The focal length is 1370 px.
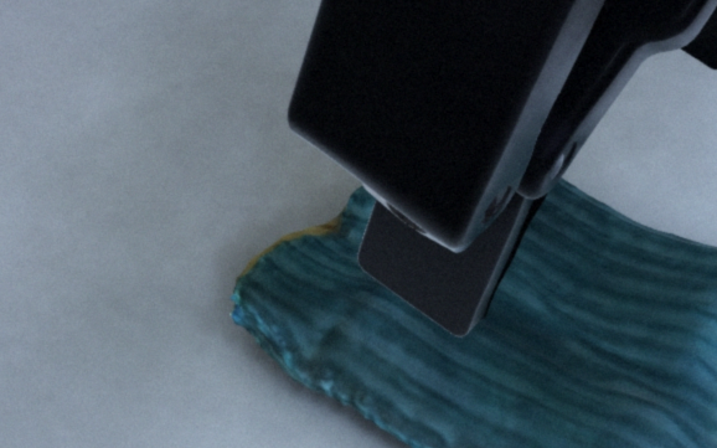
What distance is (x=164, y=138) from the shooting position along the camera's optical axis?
13.61 inches

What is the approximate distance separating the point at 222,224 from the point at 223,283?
0.80 inches

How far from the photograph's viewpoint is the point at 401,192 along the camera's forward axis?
15.9 centimetres

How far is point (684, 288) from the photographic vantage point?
0.889ft

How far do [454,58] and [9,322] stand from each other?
177mm

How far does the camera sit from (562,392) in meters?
0.252

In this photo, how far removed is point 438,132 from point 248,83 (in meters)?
0.217

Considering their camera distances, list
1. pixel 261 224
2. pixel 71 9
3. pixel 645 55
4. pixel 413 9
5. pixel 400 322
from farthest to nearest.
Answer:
pixel 71 9
pixel 261 224
pixel 400 322
pixel 645 55
pixel 413 9

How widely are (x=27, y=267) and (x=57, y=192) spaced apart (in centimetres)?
2.6

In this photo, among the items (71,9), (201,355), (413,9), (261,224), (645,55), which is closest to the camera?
(413,9)

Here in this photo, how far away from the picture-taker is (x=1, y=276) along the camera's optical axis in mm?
307

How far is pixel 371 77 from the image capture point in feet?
0.506

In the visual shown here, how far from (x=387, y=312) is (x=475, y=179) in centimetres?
11.7

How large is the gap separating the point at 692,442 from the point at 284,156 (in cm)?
13.6

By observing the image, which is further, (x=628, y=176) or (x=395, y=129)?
(x=628, y=176)

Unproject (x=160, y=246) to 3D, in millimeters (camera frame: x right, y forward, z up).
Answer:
(-45, 314, -5)

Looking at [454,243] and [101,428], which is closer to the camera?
[454,243]

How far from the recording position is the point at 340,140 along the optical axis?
0.161 metres

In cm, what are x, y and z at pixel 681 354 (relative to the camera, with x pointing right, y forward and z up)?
(6.1, 25.7, -2.4)

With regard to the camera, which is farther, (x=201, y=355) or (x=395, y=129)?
(x=201, y=355)

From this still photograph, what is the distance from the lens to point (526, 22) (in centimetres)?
13.9

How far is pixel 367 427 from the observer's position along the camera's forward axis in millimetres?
272

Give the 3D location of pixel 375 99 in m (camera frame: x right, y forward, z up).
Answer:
(0.002, 0.155, 0.014)
